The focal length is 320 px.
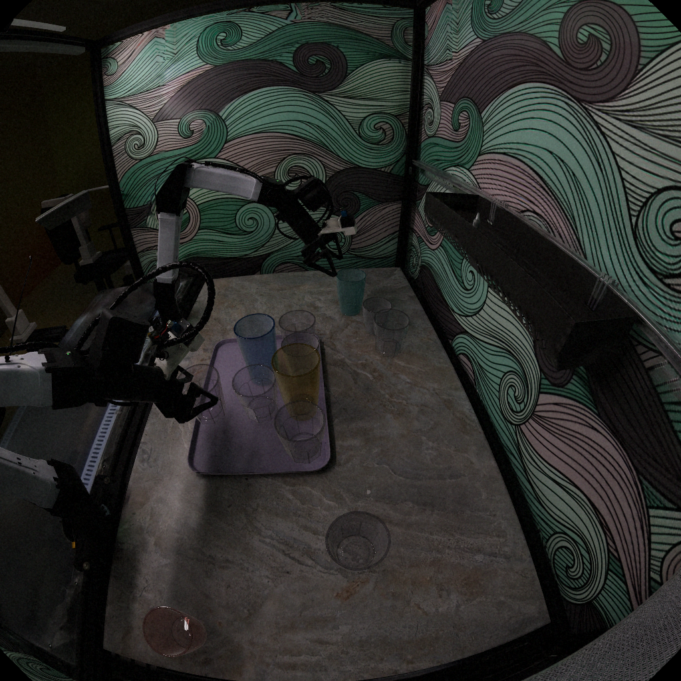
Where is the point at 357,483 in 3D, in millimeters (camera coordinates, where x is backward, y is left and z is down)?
(-500, -29, 242)

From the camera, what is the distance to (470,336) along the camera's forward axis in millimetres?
716

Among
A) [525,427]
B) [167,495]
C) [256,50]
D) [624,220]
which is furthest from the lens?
[256,50]

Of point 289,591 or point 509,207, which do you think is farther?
point 509,207

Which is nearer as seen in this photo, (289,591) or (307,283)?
(289,591)

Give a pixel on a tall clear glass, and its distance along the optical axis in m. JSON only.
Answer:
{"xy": [389, 336], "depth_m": 0.693}

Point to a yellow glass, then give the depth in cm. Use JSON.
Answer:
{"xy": [288, 366], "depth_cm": 58.1}

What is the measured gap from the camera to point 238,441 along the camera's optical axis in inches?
21.92

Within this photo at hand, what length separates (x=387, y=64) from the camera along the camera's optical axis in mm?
700

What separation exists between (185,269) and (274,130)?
1.959 feet

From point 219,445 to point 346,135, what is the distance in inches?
36.52

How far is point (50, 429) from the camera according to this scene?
52.6 centimetres

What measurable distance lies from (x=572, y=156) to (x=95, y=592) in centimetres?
99.9

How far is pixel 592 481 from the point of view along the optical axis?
0.319 metres

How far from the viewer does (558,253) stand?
0.341 m

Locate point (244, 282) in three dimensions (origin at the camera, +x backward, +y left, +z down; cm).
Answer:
(-102.7, 32.6, -19.5)

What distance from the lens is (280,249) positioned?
1079 mm

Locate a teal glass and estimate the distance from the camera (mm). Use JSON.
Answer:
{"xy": [348, 279], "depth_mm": 870}

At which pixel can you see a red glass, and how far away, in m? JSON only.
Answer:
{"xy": [180, 636], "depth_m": 0.267}

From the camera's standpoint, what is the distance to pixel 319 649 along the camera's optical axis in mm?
285

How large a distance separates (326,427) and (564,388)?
42.3 centimetres

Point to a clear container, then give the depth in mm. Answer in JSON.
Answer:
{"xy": [364, 533], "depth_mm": 408}
